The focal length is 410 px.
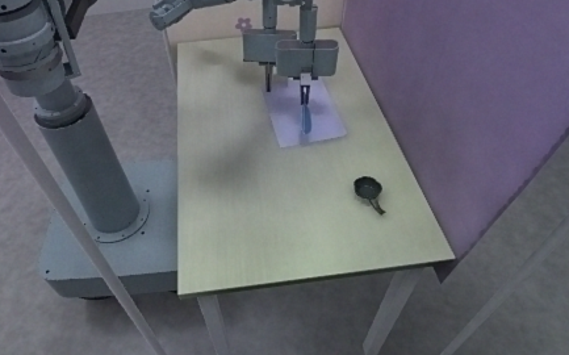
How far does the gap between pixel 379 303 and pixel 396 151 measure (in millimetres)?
749

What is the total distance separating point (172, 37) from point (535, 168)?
1230mm

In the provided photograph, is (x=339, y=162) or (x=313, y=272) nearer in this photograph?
(x=313, y=272)

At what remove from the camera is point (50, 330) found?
152.0 centimetres

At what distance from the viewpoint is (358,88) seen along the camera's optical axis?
4.295ft

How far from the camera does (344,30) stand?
4.856 ft

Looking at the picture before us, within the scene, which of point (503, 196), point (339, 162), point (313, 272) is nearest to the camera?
point (503, 196)

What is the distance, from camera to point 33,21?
472 millimetres

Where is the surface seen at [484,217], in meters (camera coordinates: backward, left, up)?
(-0.851, -0.367, -0.073)

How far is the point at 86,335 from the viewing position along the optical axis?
151.5 centimetres

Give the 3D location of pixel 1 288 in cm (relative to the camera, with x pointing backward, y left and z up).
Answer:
(-161.6, 121.2, -47.0)

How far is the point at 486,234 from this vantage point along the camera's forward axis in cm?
186.4

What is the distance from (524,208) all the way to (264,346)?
4.182ft

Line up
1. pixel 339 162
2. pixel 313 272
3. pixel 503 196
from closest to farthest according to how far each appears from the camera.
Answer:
pixel 503 196, pixel 313 272, pixel 339 162

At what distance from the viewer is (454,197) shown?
94.0 centimetres

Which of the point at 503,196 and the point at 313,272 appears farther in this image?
the point at 313,272

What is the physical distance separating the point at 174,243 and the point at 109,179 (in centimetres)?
31.5

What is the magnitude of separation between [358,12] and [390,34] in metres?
0.254

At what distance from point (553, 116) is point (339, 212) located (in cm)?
46.7

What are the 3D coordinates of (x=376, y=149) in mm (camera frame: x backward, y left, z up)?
(-1147, -230, 79)

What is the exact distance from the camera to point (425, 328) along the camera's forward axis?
160.3cm

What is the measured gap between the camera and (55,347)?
1.482 meters
